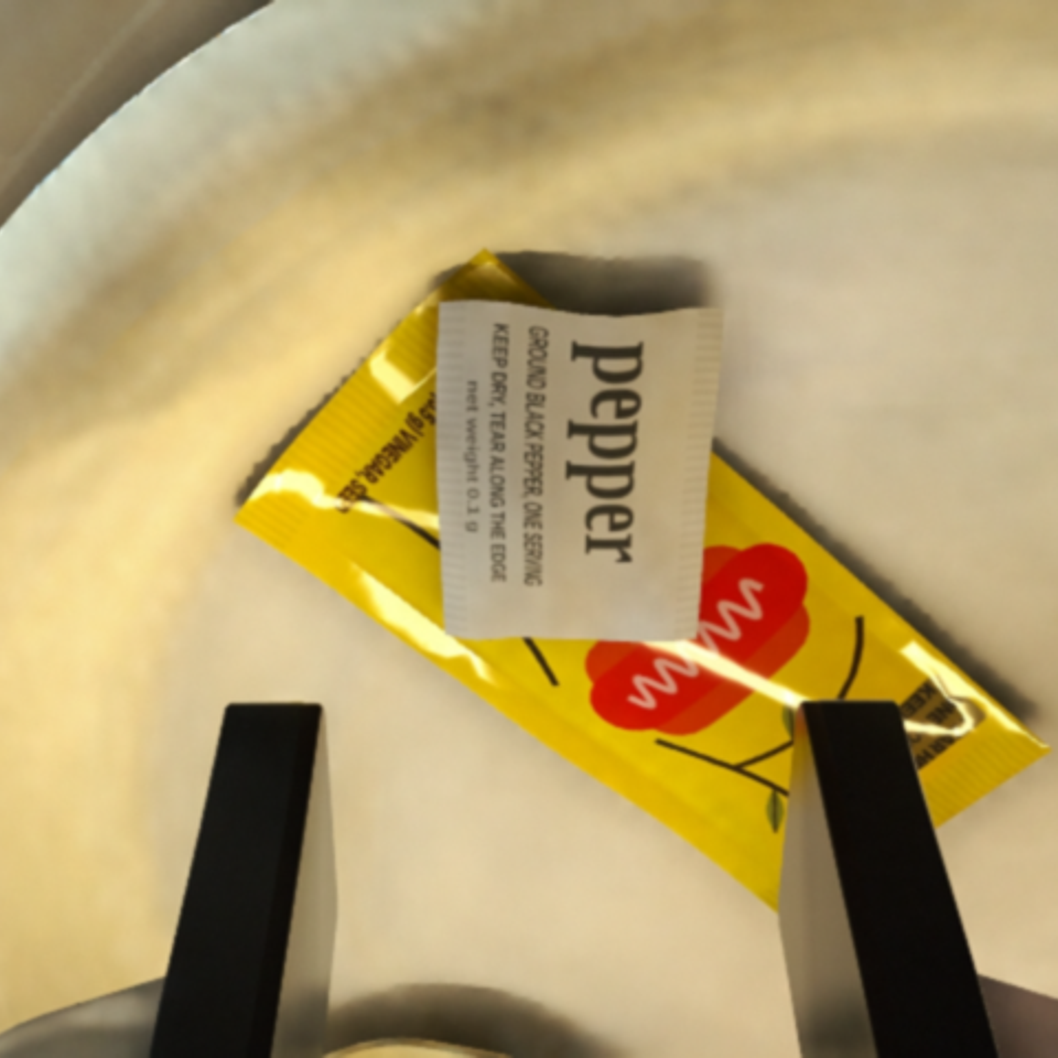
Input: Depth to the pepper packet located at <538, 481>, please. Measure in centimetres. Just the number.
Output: 16.5
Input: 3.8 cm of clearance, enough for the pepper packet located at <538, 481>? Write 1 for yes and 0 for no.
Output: 1
